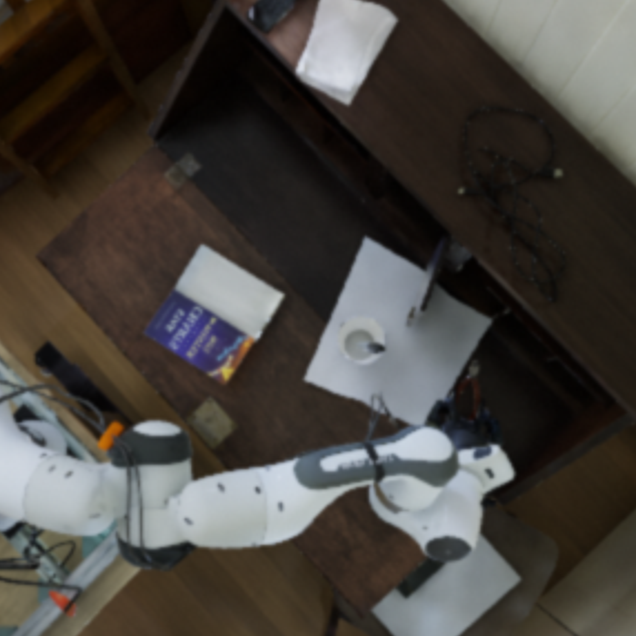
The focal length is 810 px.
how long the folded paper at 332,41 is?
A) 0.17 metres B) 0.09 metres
A
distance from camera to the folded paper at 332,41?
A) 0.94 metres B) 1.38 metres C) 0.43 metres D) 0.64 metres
B
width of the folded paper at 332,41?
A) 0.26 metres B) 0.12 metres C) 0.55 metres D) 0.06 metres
B
